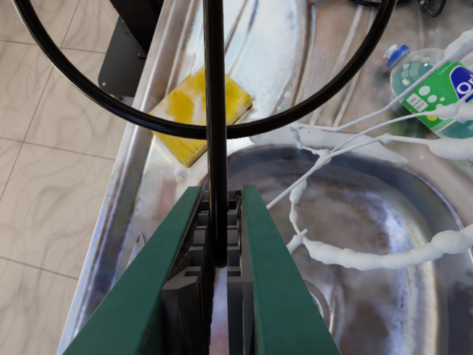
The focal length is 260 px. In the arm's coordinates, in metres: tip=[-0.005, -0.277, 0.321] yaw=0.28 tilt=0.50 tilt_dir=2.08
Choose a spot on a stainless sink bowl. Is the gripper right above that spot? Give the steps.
Stainless sink bowl: pixel (410, 178)
Spot straight below the gripper: (258, 233)
Offset right in the image ≈ 0.174 m
Offset up in the image ≈ 0.054 m
Image right, in the arm's axes = (cos(yaw), sin(yaw)) = (cos(0.28), sin(0.28)) = (0.961, 0.276)
Image up, in the arm's axes = (-sin(yaw), cos(yaw)) = (-0.276, 0.961)
Move = offset right · image right + offset up · image up = 0.174 · (0.961, 0.276) + 0.054 · (-0.276, 0.961) = (0.152, 0.100) m
New position = tip + move = (-0.005, -0.277) + (0.152, 0.100) = (0.147, -0.177) m
Distance to move = √(0.152² + 0.100²) = 0.182 m
Lined up (within 0.02 m)? 0.182 ≥ 0.02, so no
